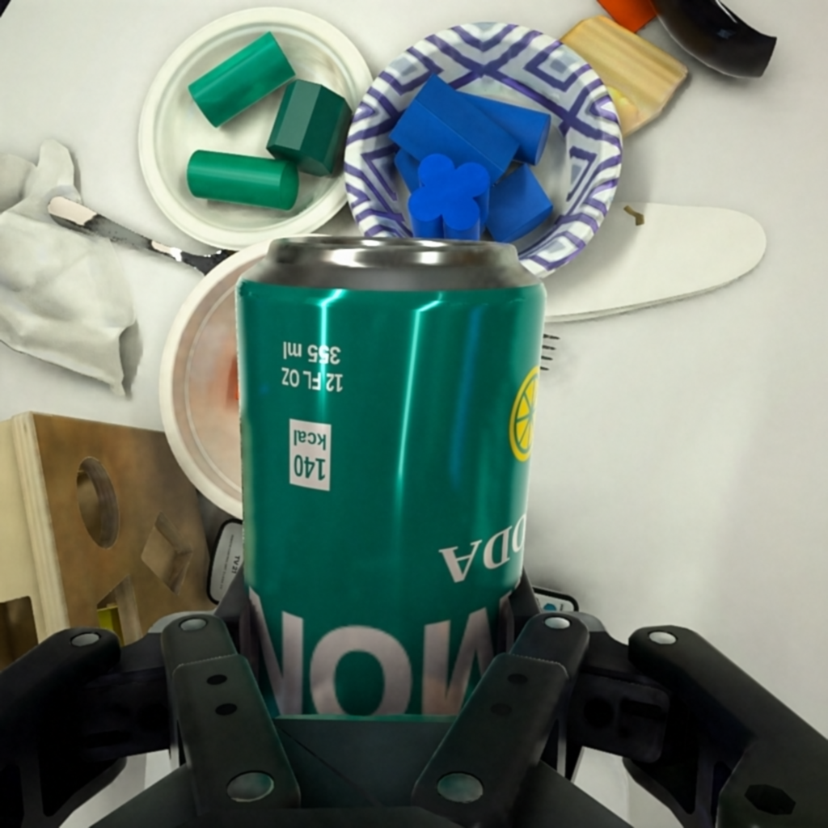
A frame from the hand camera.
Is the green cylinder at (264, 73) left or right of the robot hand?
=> left
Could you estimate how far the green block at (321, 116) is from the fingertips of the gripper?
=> 32.4 centimeters
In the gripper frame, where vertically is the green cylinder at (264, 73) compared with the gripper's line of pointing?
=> up: 19.6 centimeters
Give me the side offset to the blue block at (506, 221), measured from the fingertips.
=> right: 5.9 centimeters
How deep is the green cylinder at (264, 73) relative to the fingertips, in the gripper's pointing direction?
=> 30.0 centimeters
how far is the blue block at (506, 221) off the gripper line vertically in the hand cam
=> up: 10.8 centimeters
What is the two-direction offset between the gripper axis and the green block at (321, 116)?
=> left: 4.5 centimeters; up: 16.7 centimeters
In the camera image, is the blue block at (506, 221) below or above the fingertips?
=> above
